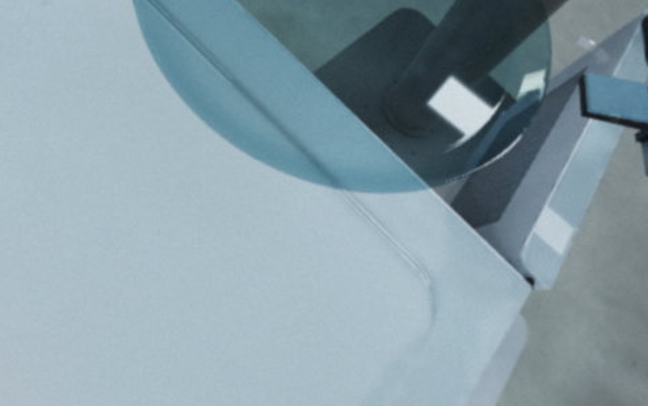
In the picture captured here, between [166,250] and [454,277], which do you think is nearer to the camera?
[166,250]

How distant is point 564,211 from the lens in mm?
256

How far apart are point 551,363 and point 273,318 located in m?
1.534

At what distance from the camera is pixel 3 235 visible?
18.2 centimetres

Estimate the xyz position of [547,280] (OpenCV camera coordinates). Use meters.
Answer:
(0.153, 0.051, 0.239)

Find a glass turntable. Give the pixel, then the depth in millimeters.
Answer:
(359, 53), 190 millimeters

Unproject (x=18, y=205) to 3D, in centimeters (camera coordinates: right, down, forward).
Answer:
(-15.8, 0.0, 18.6)

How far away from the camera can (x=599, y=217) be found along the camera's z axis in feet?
5.094

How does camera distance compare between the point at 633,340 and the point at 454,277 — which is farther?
the point at 633,340

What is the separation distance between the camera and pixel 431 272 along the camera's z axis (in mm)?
223

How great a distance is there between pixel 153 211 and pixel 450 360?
19.2 centimetres

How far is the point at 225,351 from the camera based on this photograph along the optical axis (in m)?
0.189

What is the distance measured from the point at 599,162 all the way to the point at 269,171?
266 mm

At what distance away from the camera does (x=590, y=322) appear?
4.637 ft

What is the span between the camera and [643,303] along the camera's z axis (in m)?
1.486

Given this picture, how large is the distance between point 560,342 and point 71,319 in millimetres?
1643

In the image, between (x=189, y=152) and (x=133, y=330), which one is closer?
(x=133, y=330)

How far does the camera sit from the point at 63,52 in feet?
0.685
